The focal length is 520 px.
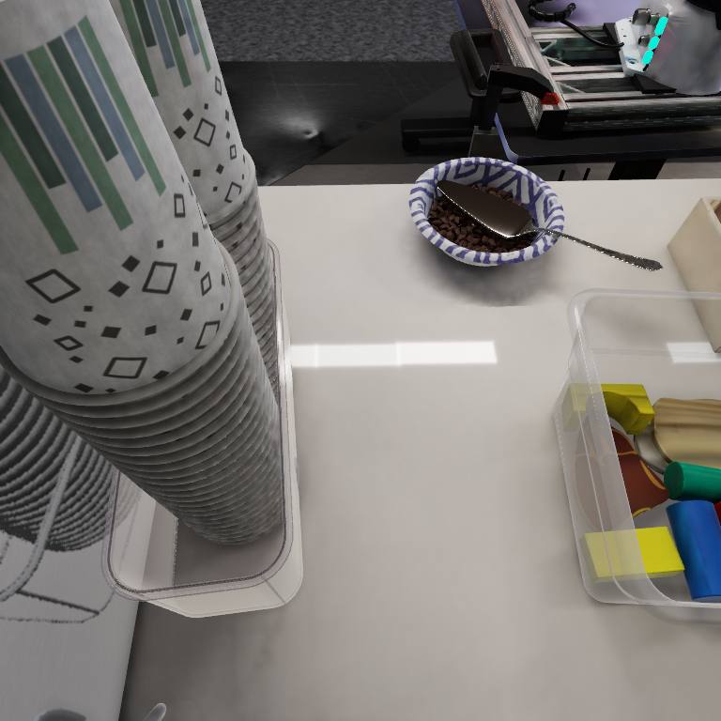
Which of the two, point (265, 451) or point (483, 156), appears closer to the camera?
point (265, 451)

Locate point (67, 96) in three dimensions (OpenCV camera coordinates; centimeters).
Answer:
(-6.2, -5.6, 10.9)

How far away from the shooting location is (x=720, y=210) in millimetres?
485

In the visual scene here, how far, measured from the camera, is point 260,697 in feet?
1.04

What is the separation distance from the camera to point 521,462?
403 mm

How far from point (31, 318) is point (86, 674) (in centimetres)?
22.6

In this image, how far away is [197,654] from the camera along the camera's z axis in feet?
1.08

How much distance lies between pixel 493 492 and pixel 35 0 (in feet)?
1.23

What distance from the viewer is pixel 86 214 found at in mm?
127

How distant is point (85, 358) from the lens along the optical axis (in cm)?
16.0

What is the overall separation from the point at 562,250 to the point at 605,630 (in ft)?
1.14

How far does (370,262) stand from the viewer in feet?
1.69

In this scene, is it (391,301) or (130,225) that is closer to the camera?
(130,225)

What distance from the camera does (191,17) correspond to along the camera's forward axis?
0.21 metres

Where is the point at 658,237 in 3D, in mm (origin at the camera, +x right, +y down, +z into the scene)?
(311, -128, 537)

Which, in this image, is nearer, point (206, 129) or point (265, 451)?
point (206, 129)

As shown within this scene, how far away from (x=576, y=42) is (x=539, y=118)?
21.8 centimetres
